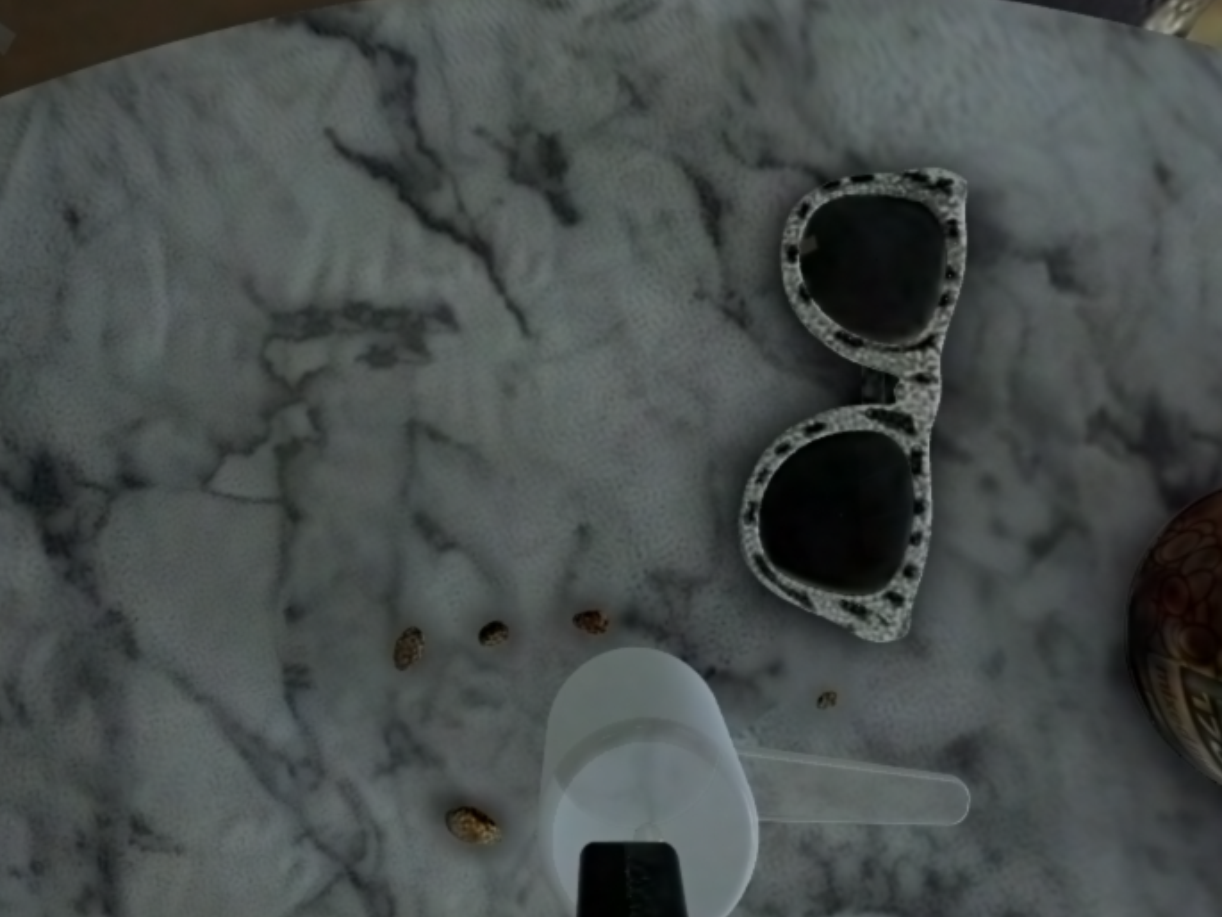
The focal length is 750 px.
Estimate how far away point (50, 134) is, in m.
0.205
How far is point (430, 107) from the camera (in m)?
0.206
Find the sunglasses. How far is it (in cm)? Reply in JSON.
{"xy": [817, 552], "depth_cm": 18.4}
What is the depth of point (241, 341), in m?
0.202
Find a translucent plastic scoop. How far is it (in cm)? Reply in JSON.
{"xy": [684, 773], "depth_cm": 14.9}
